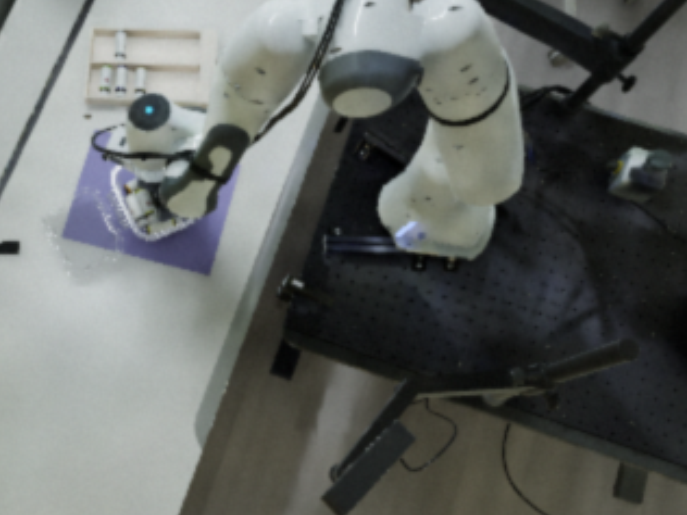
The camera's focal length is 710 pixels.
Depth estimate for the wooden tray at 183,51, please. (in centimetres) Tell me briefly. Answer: Approximately 160 cm.
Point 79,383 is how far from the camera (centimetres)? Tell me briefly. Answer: Maybe 132 cm.
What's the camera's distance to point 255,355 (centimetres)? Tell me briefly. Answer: Maybe 214 cm.
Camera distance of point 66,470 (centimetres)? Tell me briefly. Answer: 126 cm or so.
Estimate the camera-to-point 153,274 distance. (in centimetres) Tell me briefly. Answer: About 142 cm from the camera.
